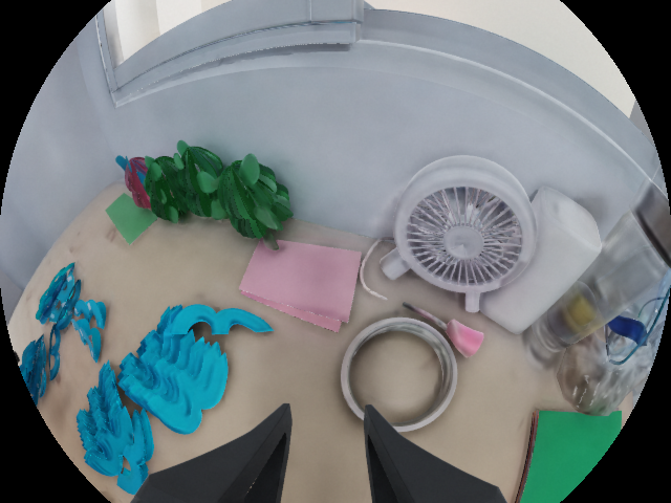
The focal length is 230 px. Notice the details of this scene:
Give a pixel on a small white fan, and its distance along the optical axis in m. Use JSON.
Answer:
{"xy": [513, 262], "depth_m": 0.151}

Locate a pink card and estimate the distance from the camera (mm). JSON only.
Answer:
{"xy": [319, 268], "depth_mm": 232}

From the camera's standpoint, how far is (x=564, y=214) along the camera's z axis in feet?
0.40

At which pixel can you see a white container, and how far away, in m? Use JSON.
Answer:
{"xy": [546, 271], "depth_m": 0.137}

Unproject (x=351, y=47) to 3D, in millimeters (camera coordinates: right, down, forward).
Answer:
(14, -170, 141)

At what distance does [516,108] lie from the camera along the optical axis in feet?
0.39

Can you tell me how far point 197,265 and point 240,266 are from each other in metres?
0.06

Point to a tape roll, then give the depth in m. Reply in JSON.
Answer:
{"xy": [447, 380], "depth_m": 0.150}

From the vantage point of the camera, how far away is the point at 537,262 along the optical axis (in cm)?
14.1

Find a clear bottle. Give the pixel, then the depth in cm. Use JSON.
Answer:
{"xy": [582, 300], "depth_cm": 11.5}

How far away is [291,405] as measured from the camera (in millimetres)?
152

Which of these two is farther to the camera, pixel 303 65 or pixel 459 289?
pixel 459 289

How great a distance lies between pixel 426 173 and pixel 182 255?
28.1 cm

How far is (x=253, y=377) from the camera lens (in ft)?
0.54

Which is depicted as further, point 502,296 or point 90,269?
point 90,269

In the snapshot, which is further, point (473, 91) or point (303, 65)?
point (303, 65)

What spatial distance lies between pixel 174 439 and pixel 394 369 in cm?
20.4

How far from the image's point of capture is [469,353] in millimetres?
160

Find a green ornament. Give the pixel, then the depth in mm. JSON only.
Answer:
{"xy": [257, 191], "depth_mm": 212}

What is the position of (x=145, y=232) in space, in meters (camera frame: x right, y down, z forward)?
(-0.297, -0.030, 0.277)

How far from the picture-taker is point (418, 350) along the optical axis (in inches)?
7.09

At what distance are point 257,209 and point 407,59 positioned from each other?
190mm

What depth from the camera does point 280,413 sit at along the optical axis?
77 millimetres
